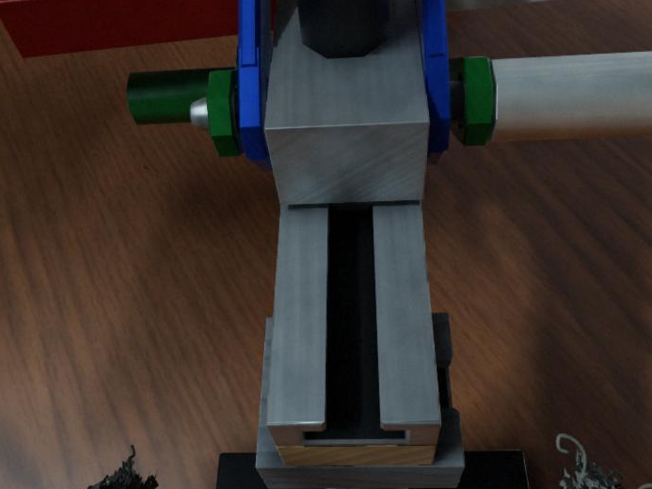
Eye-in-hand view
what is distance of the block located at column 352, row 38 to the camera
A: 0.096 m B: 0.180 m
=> A
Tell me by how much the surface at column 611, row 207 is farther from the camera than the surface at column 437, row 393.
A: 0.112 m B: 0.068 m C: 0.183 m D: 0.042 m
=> C
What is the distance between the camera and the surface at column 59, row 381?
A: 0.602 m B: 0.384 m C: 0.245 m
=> C
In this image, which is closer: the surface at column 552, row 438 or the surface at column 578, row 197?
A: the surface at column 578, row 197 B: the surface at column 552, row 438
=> B
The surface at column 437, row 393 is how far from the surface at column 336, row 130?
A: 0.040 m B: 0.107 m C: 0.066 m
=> A
